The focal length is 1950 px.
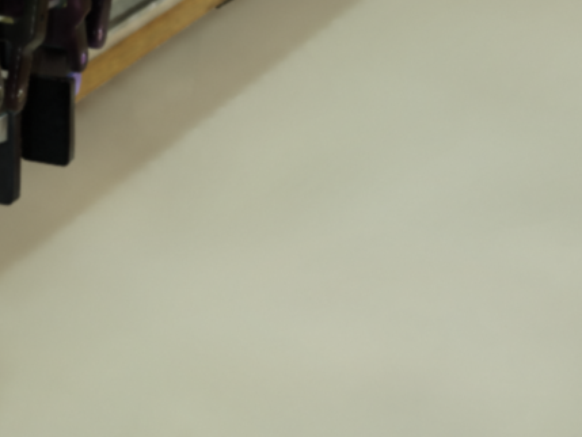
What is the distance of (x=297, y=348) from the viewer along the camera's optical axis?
124.6 centimetres

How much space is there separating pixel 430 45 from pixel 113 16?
42.1cm

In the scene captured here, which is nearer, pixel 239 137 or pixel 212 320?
pixel 212 320

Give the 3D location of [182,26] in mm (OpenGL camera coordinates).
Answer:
(-83, 147, -1497)

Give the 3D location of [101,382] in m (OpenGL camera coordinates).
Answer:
(-0.116, -0.100, -1.184)

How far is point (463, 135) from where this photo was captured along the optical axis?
1.579 m

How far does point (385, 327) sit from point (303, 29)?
1.744ft

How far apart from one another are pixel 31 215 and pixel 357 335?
26.1cm

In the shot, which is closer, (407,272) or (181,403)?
(181,403)

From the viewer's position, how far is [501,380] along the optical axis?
1238 millimetres

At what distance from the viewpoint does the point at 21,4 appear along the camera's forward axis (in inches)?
28.98

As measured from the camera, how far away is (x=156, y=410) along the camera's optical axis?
45.76 inches

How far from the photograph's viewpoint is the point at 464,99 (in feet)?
5.400

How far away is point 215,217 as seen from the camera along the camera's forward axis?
4.590 ft

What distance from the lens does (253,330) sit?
4.135ft

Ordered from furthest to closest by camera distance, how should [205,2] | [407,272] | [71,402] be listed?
[205,2] > [407,272] > [71,402]

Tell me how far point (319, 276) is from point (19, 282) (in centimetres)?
20.6

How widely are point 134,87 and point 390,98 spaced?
8.41 inches

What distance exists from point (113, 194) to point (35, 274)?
0.138 meters

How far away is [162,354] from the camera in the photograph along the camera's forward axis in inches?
48.05

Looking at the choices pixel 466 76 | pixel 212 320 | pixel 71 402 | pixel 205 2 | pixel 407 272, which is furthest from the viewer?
pixel 466 76

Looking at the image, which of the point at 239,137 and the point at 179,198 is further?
the point at 239,137

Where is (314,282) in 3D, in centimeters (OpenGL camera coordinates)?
(1.6, -4.4, -132.7)
